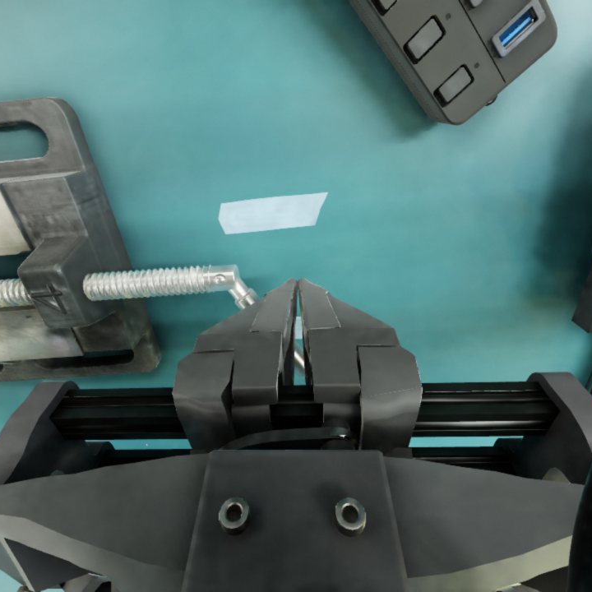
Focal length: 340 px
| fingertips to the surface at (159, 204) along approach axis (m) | 0.035 |
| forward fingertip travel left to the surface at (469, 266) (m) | 0.031 |
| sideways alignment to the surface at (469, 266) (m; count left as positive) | -0.101 |
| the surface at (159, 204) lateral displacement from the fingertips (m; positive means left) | 0.076 |
